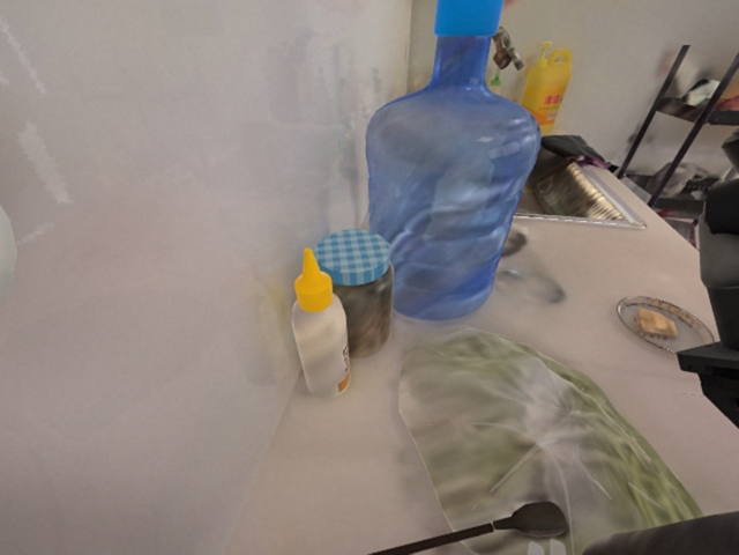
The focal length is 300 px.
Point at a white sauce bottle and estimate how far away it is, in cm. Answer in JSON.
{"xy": [331, 364], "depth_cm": 28.5}
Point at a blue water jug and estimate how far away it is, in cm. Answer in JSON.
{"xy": [469, 178], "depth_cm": 27.0}
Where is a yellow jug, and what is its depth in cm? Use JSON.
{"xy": [549, 93], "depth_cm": 101.8}
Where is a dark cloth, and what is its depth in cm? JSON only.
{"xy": [569, 143], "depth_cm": 93.4}
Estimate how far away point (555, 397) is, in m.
0.250
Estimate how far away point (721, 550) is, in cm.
9.9
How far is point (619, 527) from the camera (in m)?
0.197
